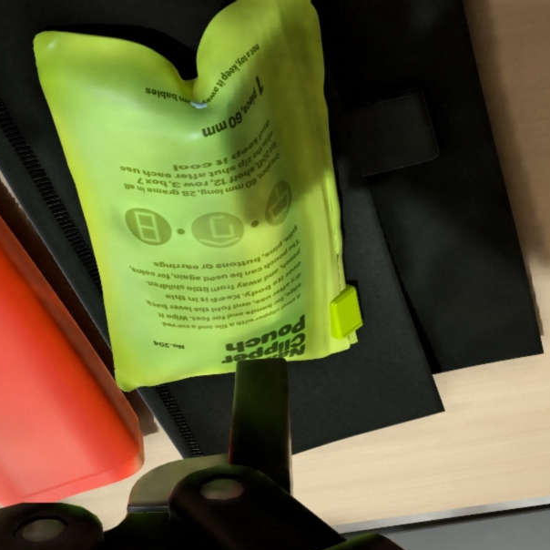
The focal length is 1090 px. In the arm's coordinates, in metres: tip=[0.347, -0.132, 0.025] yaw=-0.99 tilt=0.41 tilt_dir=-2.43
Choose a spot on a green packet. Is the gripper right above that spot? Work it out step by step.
Green packet: pixel (213, 202)
Where the gripper would land: (420, 84)
Gap right in the picture ≈ -0.046 m
Gap up in the picture ≈ -0.004 m
Picture right, in the arm's axes = (cos(yaw), sin(yaw)) = (cos(-0.99), sin(-0.99)) = (0.549, -0.836)
Picture up, in the arm's axes = (-sin(yaw), cos(yaw)) = (0.836, 0.549)
Move = gap right × picture right + gap up × picture up = -0.046 × (0.549, -0.836) + (-0.004) × (0.836, 0.549) = (-0.029, 0.036) m
Goal = tip + move = (0.347, -0.132) + (-0.029, 0.036) = (0.318, -0.096) m
Distance to move = √((-0.029)² + 0.036²) = 0.046 m
Lined up (within 0.02 m)? 0.046 ≥ 0.02, so no
